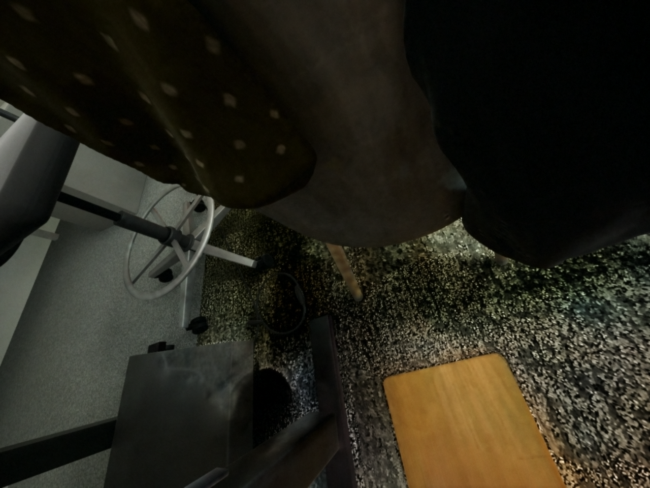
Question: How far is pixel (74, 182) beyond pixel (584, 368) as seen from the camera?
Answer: About 84.4 centimetres.

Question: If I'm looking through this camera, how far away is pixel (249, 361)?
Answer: About 74.2 centimetres.

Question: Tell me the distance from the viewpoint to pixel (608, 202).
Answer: About 7.8 centimetres.

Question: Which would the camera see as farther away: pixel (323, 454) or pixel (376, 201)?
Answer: Pixel (323, 454).

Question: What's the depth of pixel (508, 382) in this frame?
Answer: About 54.6 centimetres.

